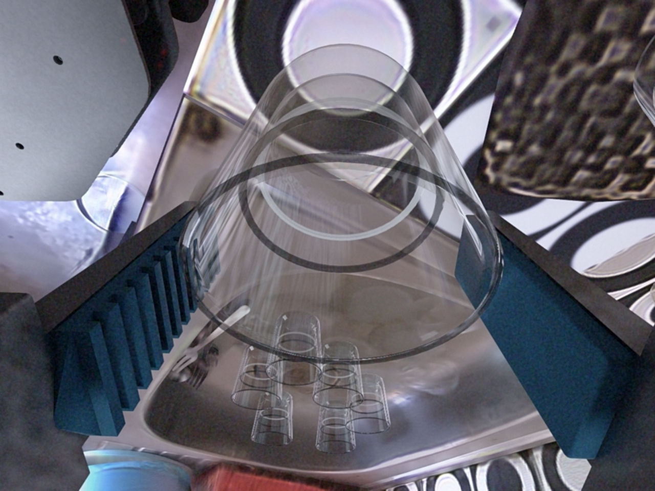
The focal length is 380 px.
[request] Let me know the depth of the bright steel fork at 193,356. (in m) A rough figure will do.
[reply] 0.45 metres.
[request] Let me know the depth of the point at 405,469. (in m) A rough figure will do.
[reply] 0.58 metres.
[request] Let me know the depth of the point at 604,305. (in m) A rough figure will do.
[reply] 0.05 metres.
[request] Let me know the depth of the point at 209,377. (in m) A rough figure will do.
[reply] 0.53 metres.
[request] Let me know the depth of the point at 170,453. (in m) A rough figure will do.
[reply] 0.55 metres.
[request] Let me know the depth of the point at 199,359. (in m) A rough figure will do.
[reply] 0.47 metres.
